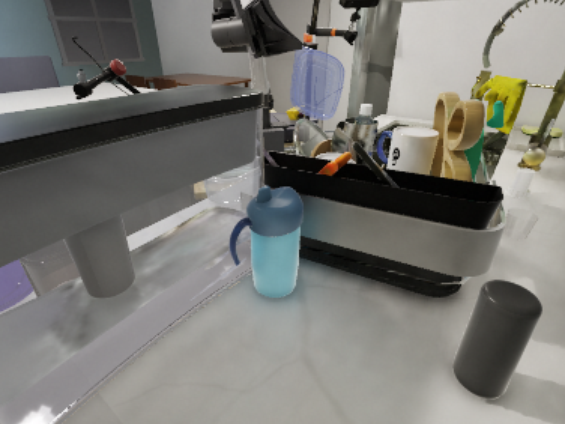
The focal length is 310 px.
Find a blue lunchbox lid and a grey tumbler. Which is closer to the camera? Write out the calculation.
Blue lunchbox lid: at (325, 71), depth ≈ 66.5 cm
Grey tumbler: at (483, 367), depth ≈ 29.5 cm
Comparison: 29.5 < 66.5
Answer: grey tumbler
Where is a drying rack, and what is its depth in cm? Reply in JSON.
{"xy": [427, 250], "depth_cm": 37.0}
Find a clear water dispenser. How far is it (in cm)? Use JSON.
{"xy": [59, 287], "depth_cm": 25.4}
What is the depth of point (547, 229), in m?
0.57
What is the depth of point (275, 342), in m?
0.37
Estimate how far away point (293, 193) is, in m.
0.40
